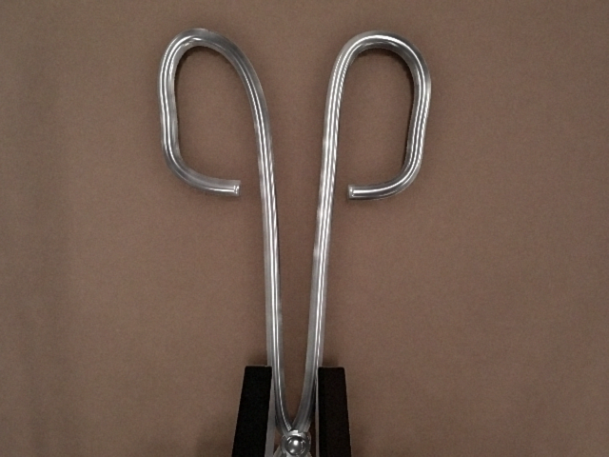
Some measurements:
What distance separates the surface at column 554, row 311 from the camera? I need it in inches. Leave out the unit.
4.9
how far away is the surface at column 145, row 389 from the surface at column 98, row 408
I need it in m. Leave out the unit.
0.015
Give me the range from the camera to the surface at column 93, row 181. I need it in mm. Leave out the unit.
124
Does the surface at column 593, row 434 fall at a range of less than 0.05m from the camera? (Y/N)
N
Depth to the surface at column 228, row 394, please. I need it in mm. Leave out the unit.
123
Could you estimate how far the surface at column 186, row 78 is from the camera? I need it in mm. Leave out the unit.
124
